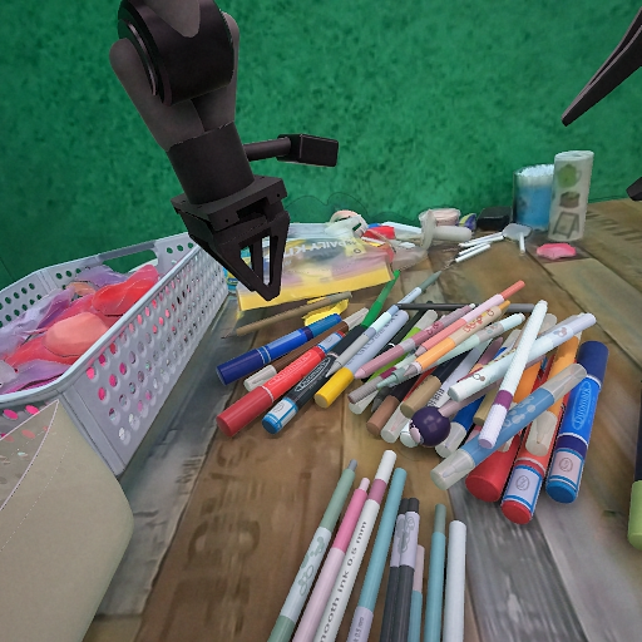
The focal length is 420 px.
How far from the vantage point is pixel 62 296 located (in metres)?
0.474

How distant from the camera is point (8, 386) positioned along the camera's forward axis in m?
0.342

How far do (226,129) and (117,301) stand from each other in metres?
0.199

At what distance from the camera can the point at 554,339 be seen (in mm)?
292

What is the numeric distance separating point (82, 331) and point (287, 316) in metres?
0.195

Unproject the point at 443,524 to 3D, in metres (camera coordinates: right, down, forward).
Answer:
(0.067, 0.112, 0.231)

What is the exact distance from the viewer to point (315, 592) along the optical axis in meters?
0.209

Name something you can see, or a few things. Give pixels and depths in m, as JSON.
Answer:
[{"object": "white pen", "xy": [457, 566], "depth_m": 0.208}, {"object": "teal pen", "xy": [359, 633], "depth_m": 0.190}, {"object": "white plastic basket", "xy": [97, 421], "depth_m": 0.254}, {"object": "orange beige pen", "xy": [468, 331], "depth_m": 0.325}, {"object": "blue marker", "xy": [232, 373], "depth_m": 0.385}]

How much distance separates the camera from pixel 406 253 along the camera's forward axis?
0.560 m

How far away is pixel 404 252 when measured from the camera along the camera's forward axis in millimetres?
562

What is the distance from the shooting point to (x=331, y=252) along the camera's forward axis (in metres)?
0.507

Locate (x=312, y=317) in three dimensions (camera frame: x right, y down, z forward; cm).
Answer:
(-0.9, -0.3, 45.0)

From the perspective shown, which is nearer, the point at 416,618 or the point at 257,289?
the point at 416,618

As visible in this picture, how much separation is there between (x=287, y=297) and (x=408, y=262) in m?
0.176

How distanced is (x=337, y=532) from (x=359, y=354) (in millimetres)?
164

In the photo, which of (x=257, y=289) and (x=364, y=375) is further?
(x=257, y=289)

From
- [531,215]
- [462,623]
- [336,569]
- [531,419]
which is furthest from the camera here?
[531,215]

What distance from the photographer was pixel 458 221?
0.621 meters
